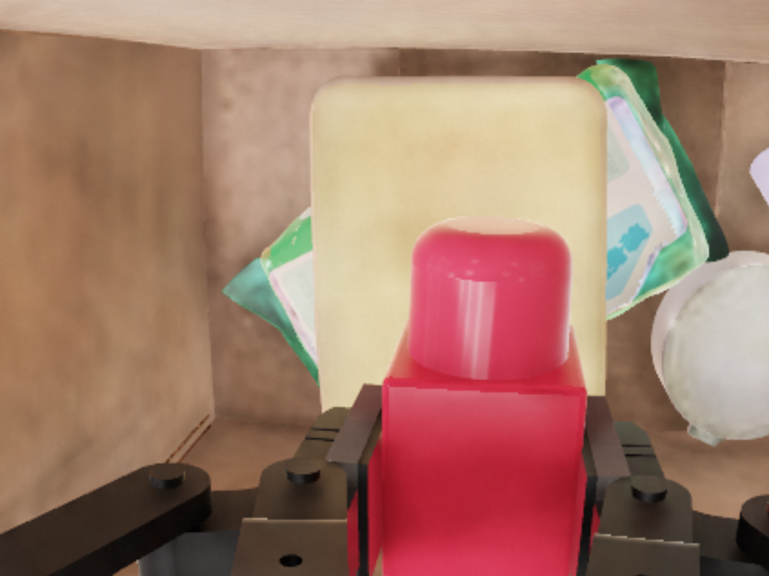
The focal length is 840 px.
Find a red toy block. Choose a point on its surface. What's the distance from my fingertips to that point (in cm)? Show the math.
Where the fingertips would meet: pixel (480, 451), depth ≈ 15.0 cm
Red toy block: pixel (460, 513), depth ≈ 12.9 cm
Ahead = object depth - fingertip depth = 12.9 - 15.0 = -2.1 cm
Right of the fingertips ≈ -0.4 cm
Down from the fingertips ≈ 0.4 cm
Total distance = √(ahead² + right² + down²) = √((-2.1)² + (-0.4)² + 0.4²) = 2.2 cm
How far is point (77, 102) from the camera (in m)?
0.169
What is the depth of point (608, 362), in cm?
26.3
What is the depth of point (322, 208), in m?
0.204
